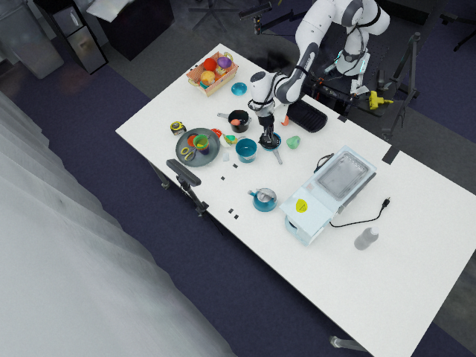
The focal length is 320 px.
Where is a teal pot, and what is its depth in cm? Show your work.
Position in the image: (249, 146)
Edge pixels: (244, 162), (247, 137)
Span in pixels = √((247 − 244)² + (162 − 137)²) = 25 px
Physical span ≈ 13.6 cm
Distance from the camera = focal length × physical span / span in pixels = 320 × 13.6 / 25 = 174.1 cm
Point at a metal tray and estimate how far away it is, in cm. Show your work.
Position in the image: (335, 176)
Edge pixels: (331, 163), (355, 187)
Span in pixels = √((355 − 331)² + (187 − 163)²) = 34 px
Physical span ≈ 14.9 cm
Distance from the camera = focal length × physical span / span in pixels = 320 × 14.9 / 34 = 140.2 cm
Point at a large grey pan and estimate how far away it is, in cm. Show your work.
Position in the image: (213, 152)
Edge pixels: (175, 147), (219, 147)
Span in pixels = 219 − 175 = 44 px
Physical span ≈ 24.8 cm
Distance from the camera = focal length × physical span / span in pixels = 320 × 24.8 / 44 = 180.4 cm
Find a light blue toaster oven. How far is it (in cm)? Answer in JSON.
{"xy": [316, 213], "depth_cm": 133.0}
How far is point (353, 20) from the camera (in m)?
1.271
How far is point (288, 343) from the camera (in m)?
1.993
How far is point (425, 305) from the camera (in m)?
1.334
